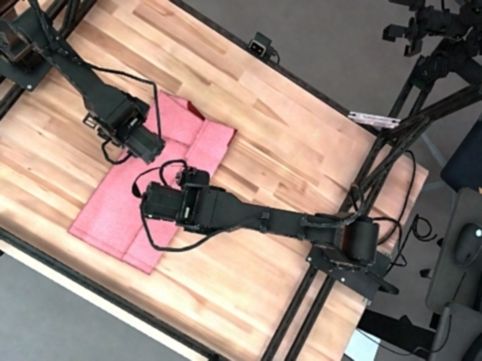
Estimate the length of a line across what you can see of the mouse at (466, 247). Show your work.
Real size ≈ 12.1 cm
Endpoints: (461, 265), (476, 222)
Size in pixels = sqrt((476 - 461)^2 + (265 - 222)^2) = 46 px
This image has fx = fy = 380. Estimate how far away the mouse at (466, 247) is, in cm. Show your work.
Depth = focal length * real size / size in pixels = 380 * 12.1 / 46 = 100.0 cm
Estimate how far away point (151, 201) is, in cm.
62.4
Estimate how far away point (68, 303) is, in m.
1.615
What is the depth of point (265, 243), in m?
0.982
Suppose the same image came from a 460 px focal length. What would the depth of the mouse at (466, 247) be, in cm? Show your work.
Depth = focal length * real size / size in pixels = 460 * 12.1 / 46 = 121.0 cm
